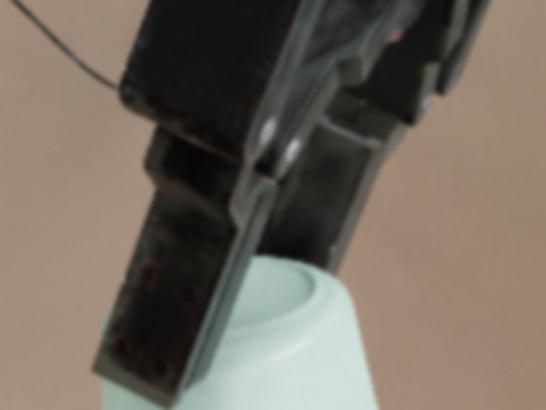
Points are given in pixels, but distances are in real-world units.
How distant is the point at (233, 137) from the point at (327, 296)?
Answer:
Looks like 3 inches.
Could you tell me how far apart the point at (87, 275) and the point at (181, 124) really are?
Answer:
Somewhere around 14 inches.
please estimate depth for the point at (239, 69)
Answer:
Somewhere near 11 inches.
